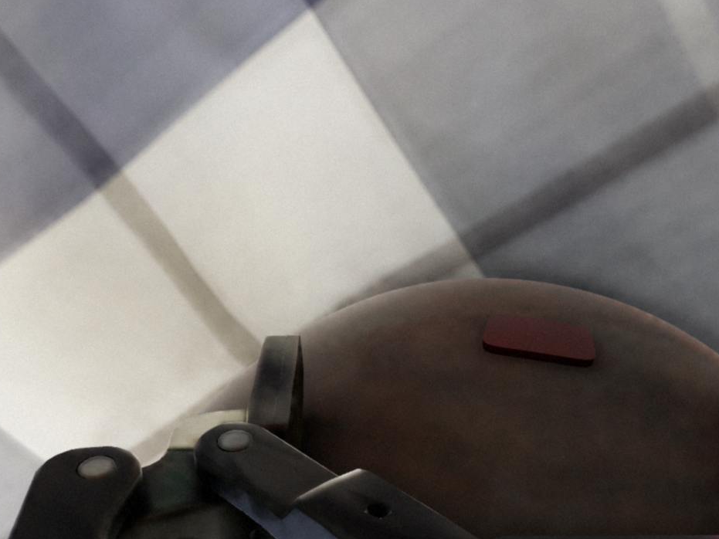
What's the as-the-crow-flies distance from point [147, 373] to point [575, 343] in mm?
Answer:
140 mm.
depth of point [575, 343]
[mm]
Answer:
168 mm.
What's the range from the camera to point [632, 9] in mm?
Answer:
194 mm.
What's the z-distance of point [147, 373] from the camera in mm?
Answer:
251 mm.
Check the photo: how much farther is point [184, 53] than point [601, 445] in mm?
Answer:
72 mm.
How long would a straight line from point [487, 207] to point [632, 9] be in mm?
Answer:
63 mm.
